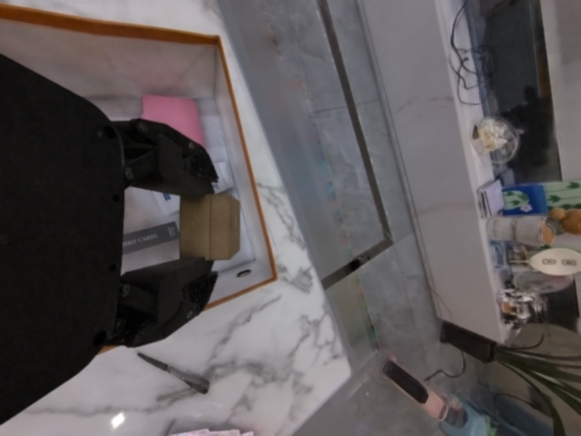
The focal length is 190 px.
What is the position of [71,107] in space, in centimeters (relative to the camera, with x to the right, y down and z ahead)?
(-6.1, -3.1, 5.2)

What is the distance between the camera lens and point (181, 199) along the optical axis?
160 mm

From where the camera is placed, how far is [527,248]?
867 mm

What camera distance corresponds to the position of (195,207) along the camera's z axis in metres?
0.16

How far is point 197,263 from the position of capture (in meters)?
0.14

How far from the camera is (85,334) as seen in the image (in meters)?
0.06

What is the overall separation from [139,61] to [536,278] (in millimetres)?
1616

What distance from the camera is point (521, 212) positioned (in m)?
0.89

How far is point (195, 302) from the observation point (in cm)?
13.7

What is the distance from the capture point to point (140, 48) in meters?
0.20

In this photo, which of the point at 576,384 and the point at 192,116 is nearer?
the point at 192,116

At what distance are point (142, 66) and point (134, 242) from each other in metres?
0.21

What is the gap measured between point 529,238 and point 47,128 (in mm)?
1308

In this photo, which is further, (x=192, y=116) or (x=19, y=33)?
(x=192, y=116)

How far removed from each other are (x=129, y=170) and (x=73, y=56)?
0.23m

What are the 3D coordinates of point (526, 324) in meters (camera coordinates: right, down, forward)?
(1.340, 0.607, 1.067)
